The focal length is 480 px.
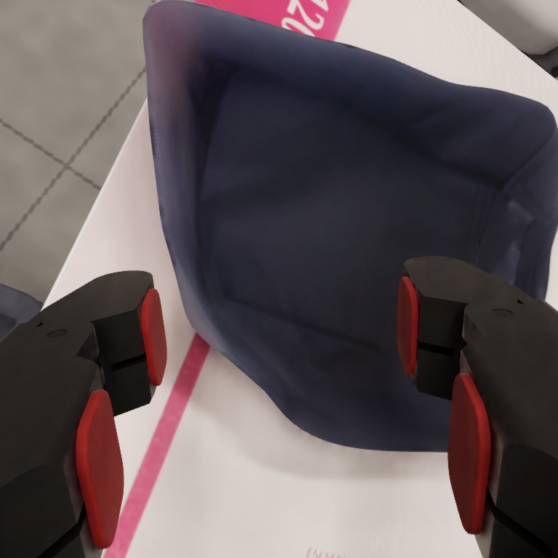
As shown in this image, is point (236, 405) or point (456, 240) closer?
point (236, 405)

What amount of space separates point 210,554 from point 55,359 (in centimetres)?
24.2

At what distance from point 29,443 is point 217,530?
257 mm

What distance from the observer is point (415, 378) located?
174mm

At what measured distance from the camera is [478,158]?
1.401ft

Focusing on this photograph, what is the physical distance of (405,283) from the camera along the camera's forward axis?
180 mm

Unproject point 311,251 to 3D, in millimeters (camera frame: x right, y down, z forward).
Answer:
(24, -20, 354)

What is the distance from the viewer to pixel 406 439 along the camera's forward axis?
1.054 ft

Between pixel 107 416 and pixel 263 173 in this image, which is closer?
pixel 107 416

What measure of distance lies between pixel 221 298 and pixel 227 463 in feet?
0.368

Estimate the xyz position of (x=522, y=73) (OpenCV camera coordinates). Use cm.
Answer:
(24.2, -20.4, 47.1)

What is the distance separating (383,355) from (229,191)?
172 mm

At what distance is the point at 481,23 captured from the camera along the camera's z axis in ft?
1.493

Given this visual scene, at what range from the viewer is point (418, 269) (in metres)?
0.188

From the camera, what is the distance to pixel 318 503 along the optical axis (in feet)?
1.128

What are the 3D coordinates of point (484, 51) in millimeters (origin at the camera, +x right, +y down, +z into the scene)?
(196, -217, 453)

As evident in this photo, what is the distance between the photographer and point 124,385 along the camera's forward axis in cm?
16.8

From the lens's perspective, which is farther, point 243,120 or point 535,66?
point 535,66

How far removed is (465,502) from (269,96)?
0.306 m

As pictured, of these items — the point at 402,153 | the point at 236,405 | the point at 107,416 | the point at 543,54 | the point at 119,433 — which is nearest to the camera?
the point at 107,416

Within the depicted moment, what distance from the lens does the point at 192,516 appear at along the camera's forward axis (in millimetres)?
309

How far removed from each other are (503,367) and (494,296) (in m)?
0.051

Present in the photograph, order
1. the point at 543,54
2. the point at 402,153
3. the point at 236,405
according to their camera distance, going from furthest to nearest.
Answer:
the point at 543,54, the point at 402,153, the point at 236,405
